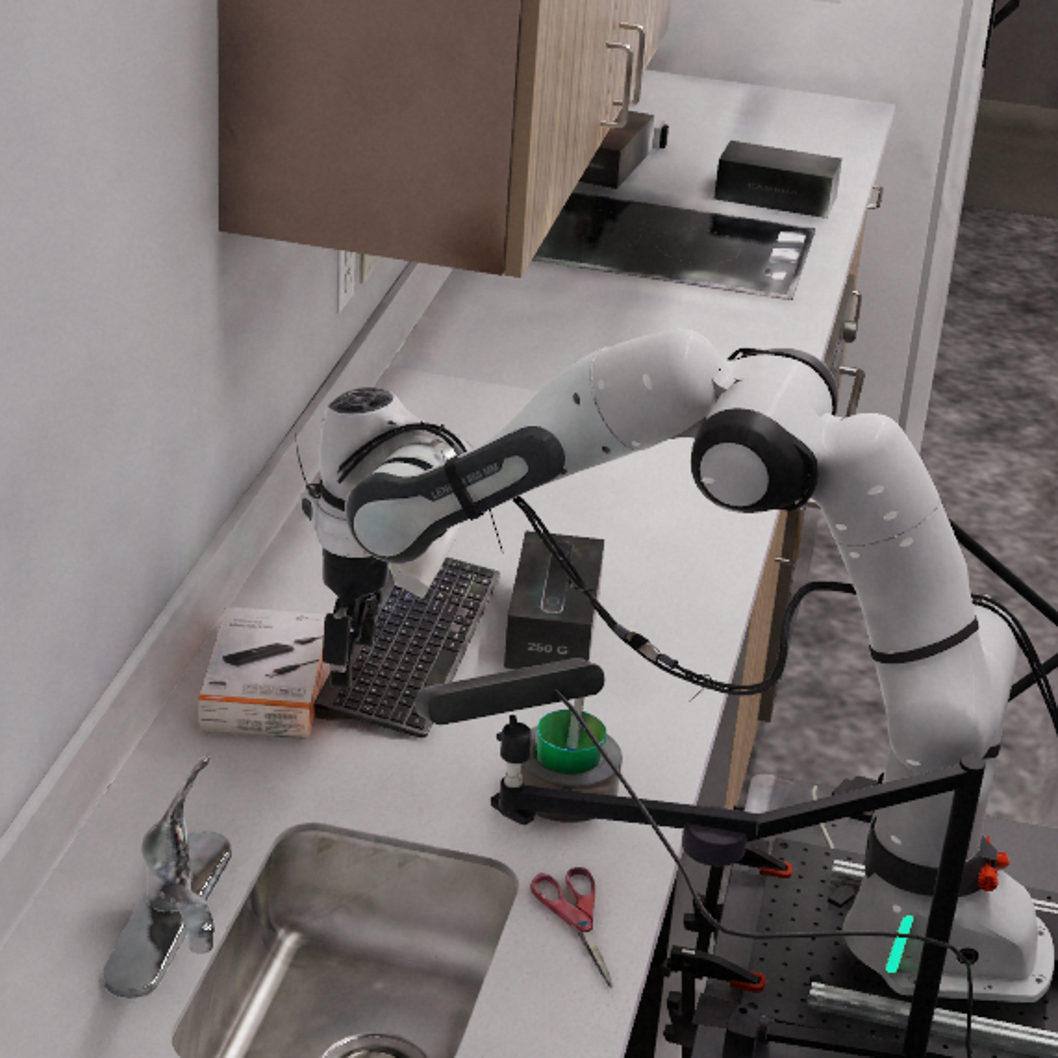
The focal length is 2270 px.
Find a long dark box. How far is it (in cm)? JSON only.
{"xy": [803, 175], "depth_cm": 393.9}
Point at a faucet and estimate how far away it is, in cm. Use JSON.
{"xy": [143, 947], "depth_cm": 223.1}
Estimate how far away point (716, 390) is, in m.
2.226
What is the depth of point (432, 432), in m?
2.403
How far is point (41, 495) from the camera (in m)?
2.184
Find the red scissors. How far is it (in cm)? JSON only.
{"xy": [567, 910], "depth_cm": 232.6}
